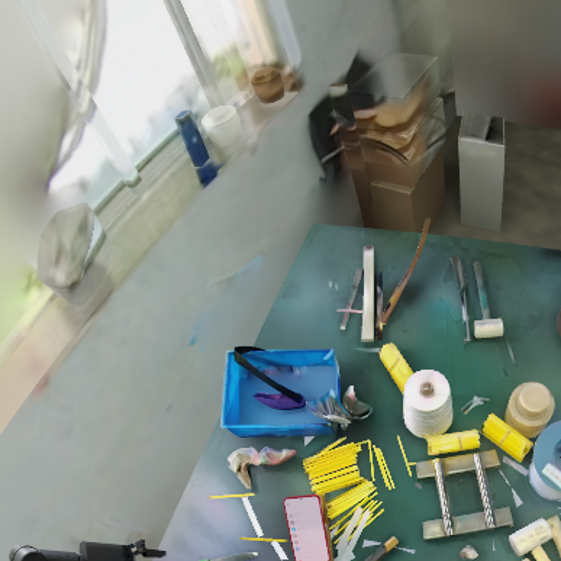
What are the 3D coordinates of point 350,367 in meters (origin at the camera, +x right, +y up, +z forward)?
(0.184, -0.229, 1.232)

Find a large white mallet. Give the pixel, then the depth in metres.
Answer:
(528, 534), 0.790 metres

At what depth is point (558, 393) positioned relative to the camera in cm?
100.3

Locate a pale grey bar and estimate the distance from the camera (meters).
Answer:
(367, 326), 1.271 meters

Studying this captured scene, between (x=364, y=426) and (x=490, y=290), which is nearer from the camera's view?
(x=364, y=426)

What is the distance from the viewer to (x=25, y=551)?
69.6cm

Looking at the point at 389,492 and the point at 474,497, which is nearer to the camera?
the point at 474,497

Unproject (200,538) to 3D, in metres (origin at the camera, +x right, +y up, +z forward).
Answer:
(-0.205, -0.635, 1.047)

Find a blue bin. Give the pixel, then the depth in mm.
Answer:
[280,367], 1293 mm

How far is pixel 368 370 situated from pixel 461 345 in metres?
0.25

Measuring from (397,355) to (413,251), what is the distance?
39.1cm

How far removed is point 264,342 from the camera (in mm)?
1365

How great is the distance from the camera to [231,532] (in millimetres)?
1038

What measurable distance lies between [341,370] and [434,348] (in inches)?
9.96

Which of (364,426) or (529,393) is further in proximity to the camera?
(364,426)

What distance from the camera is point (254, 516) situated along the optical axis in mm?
1046

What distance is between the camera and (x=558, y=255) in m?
1.24

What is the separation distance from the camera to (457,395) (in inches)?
42.97

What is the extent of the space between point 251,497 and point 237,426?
0.603ft

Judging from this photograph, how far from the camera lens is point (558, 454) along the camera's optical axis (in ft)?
2.68
